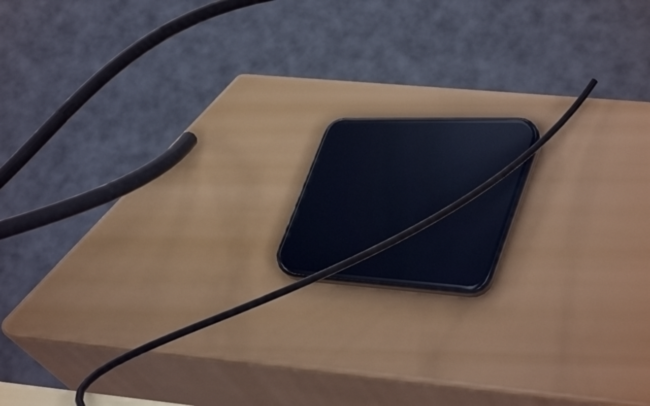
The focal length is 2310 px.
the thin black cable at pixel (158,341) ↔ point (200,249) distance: 13.1 centimeters.
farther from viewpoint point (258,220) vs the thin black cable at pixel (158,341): Point (258,220).
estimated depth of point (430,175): 83.2 centimeters.
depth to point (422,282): 81.9 centimeters.
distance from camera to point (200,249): 85.2 centimeters.
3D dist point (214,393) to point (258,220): 7.9 centimeters.
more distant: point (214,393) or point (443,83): Point (443,83).
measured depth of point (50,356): 87.8 centimeters.
